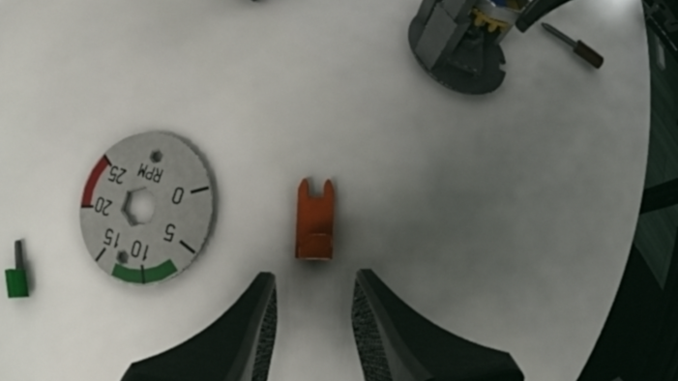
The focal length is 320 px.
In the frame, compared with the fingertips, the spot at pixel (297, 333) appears lower.
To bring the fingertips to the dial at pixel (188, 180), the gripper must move 0.058 m left, 0.033 m up and 0.038 m forward.
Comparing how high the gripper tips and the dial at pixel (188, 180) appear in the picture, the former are lower.
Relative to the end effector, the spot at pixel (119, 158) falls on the left.
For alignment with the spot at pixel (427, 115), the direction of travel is right.
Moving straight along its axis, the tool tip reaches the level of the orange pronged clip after 0.029 m.
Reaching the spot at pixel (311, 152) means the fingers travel 0.000 m left, 0.043 m up and 0.048 m forward.
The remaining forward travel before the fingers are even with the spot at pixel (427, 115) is 0.059 m.
